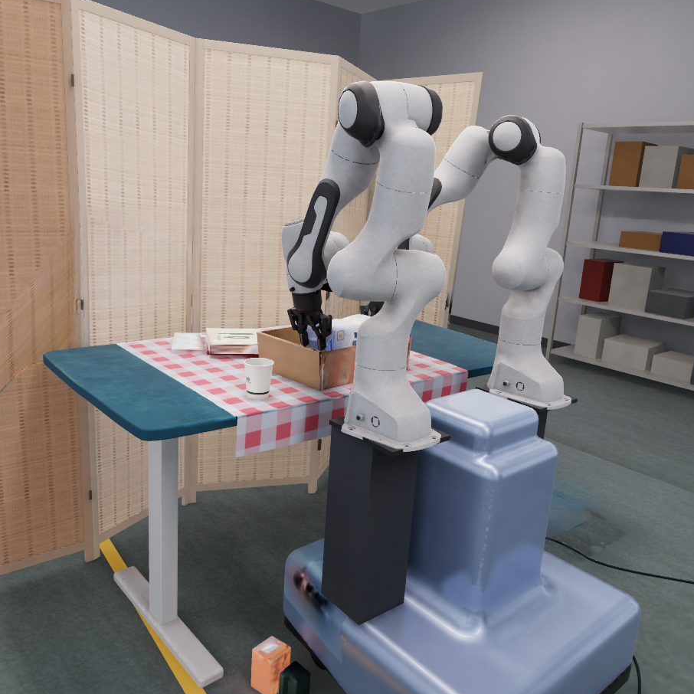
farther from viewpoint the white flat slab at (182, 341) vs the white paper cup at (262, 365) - the white flat slab
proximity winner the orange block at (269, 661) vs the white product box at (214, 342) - the orange block
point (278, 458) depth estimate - 2.58 m
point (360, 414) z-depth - 1.35 m
